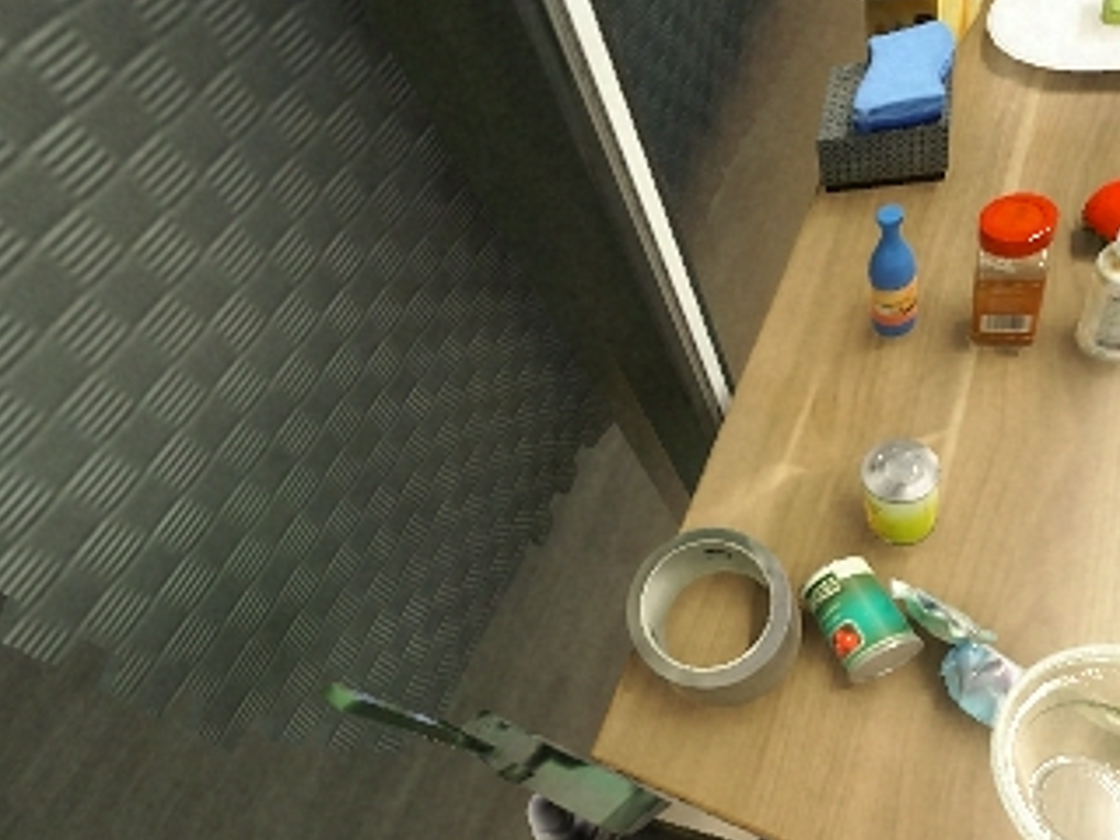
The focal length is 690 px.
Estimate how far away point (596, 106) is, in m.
0.37
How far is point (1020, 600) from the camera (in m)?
0.42
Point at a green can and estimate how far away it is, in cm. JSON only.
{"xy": [866, 652], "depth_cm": 39.0}
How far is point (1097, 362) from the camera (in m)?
0.48
